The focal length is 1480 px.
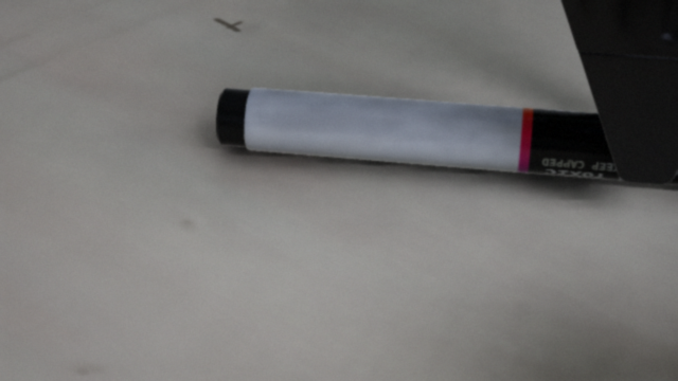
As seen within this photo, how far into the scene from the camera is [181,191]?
0.32 meters

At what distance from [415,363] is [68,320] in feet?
0.22

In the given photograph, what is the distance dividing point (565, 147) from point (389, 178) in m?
0.04

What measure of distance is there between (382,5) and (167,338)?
16.9cm

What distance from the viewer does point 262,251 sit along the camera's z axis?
0.990 ft

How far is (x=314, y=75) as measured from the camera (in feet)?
1.23

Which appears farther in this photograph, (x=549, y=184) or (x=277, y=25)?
(x=277, y=25)

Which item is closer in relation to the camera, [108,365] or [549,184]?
[108,365]

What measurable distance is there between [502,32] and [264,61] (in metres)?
0.07

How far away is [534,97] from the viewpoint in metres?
0.37

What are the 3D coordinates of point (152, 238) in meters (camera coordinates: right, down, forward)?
(-0.039, 0.010, 0.305)

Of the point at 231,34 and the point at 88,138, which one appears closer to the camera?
the point at 88,138

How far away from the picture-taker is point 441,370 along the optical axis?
0.878ft

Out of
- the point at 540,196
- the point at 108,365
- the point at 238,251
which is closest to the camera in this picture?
the point at 108,365

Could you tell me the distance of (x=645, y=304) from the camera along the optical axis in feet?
0.95

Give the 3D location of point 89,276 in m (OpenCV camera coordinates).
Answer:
(-0.049, 0.017, 0.292)

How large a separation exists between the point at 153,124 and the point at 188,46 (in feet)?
0.15

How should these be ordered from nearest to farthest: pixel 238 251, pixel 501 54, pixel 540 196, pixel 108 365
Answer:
1. pixel 108 365
2. pixel 238 251
3. pixel 540 196
4. pixel 501 54

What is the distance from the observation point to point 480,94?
1.207 ft

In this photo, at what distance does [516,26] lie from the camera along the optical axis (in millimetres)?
406

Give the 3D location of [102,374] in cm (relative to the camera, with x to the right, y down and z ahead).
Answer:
(-4.2, 3.3, 26.4)

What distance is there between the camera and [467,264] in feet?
0.98
